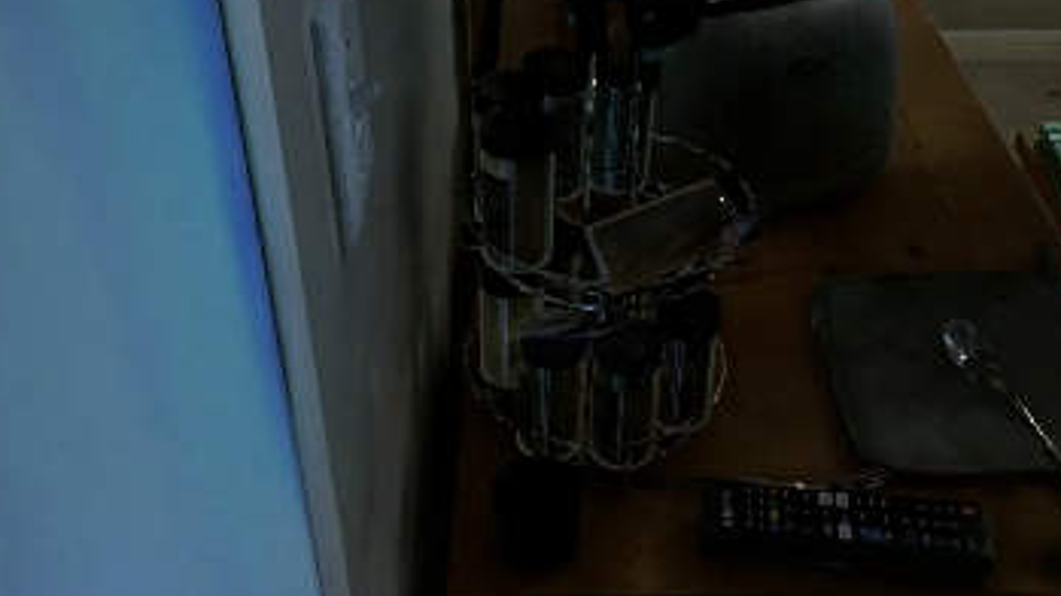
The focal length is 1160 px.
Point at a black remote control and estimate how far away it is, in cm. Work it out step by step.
Location: (895, 545)
Edge pixels: (699, 517), (993, 541)
Size in the image = sqrt((993 - 699)**2 + (541 - 517)**2) = 295 px
True size ~ 17.2 cm
Distance from the camera = focal length * true size / size in the image = 1160 * 17.2 / 295 = 67.6 cm
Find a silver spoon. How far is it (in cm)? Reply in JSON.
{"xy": [959, 348], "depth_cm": 83.4}
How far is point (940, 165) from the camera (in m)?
1.06
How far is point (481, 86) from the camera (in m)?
0.69
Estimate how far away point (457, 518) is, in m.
0.74
